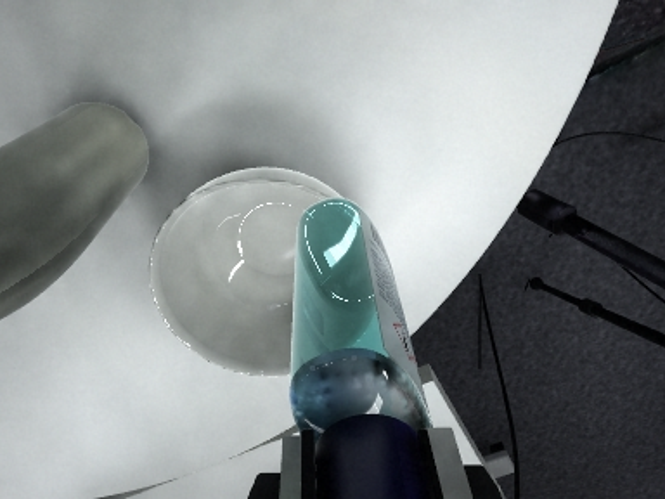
Which of the metal bottle seen at [89, 174] and the teal hand sanitizer bottle seen at [342, 260] is at the greater distance from the camera? The metal bottle.
Need depth of pixel [553, 64] from the camera. I need it in mm. 366 mm.
Let me know how far beyond pixel [478, 28] pixel [534, 231] sits along the viewing direction. I need it in mm. 887 mm.
Answer this for the image: pixel [525, 32] closer to the camera than pixel [620, 288]? Yes.
am i right that pixel [575, 167] is further from camera than pixel [591, 21] Yes.
